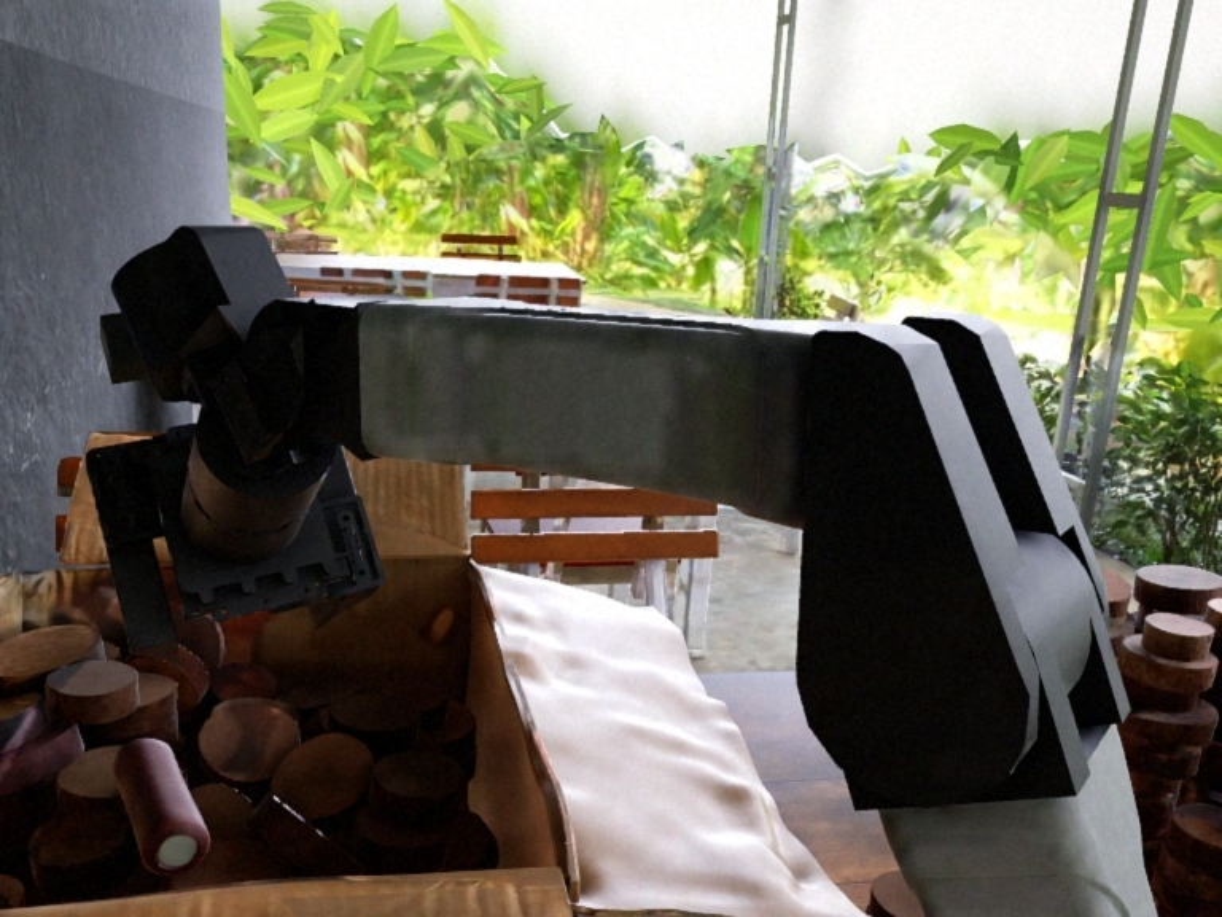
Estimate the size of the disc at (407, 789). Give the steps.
True size: about 5.4 cm
Endpoints: (369, 789), (464, 789)
Apparent size = 464 - 369 = 95 px
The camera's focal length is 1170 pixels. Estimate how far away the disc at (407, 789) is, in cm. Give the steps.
Depth = focal length * true size / apparent size = 1170 * 5.4 / 95 = 66.5 cm
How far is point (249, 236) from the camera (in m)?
0.50
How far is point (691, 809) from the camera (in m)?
0.61
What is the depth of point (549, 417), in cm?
38.1
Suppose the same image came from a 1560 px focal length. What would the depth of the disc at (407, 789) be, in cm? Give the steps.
Depth = focal length * true size / apparent size = 1560 * 5.4 / 95 = 88.7 cm
